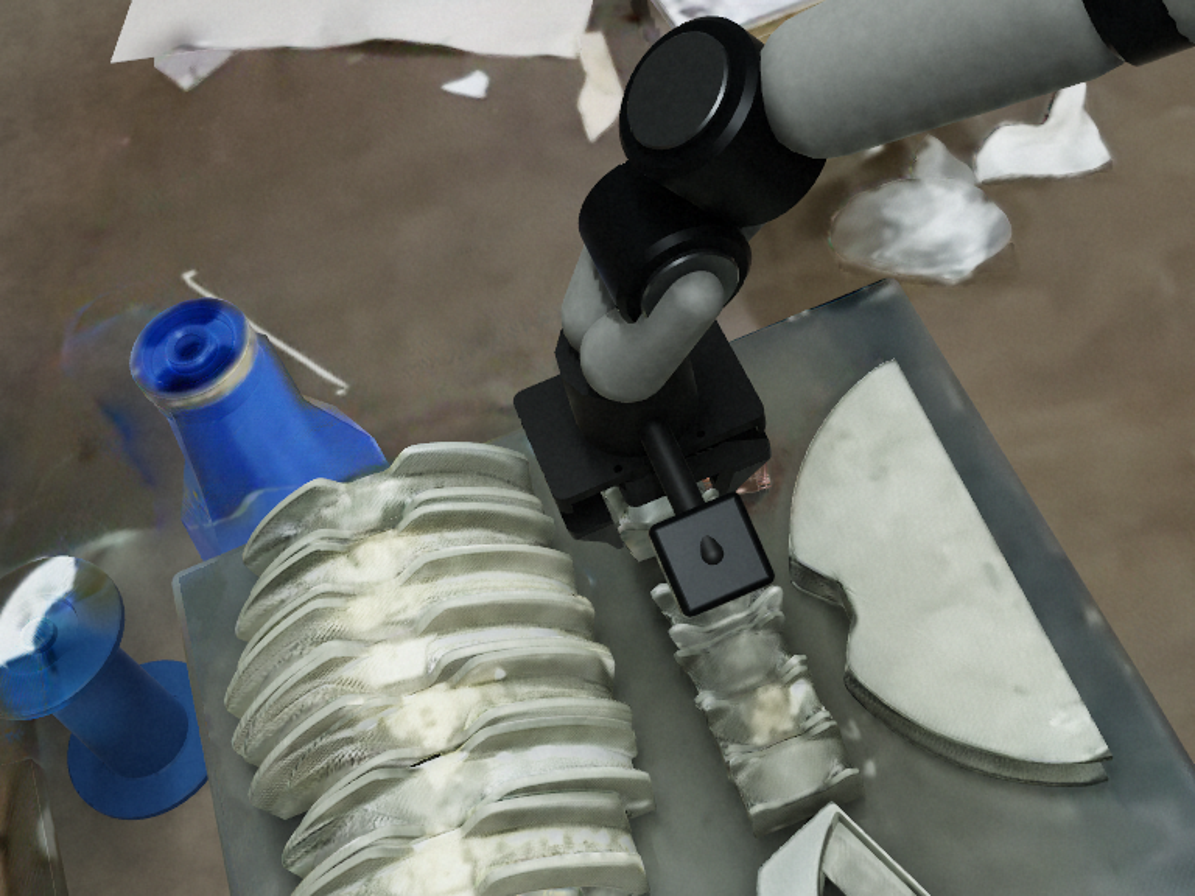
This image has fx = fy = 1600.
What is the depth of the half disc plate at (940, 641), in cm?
80.8
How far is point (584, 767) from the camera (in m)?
0.75
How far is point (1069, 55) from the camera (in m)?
0.51
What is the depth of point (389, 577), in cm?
79.7
